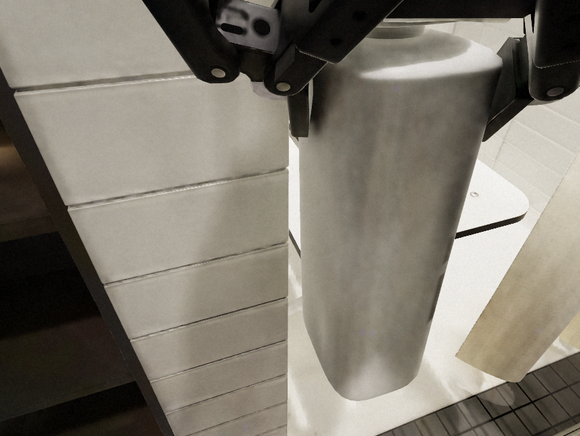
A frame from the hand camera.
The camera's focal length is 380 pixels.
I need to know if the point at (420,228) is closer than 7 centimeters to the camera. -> Nope.
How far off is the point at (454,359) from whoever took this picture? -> Approx. 86.0 centimeters.
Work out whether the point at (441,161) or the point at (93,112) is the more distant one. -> The point at (93,112).
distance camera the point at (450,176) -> Approx. 13.6 centimeters.
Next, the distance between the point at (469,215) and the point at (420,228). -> Approx. 39.4 centimeters.
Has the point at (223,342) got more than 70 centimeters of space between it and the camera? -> Nope.
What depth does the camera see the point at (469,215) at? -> Approx. 49.4 centimeters.
